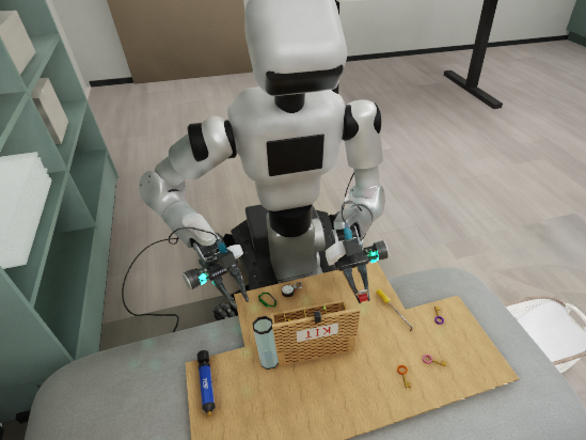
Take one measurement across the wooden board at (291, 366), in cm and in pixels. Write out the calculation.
Real span ≈ 66.6 cm
Edge pixels: (188, 402), (465, 306)
Span in the image = √((465 − 188)² + (402 − 306)²) = 293 px
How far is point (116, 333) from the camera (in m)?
1.407
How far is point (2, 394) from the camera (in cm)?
109.6
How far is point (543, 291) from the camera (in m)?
1.584
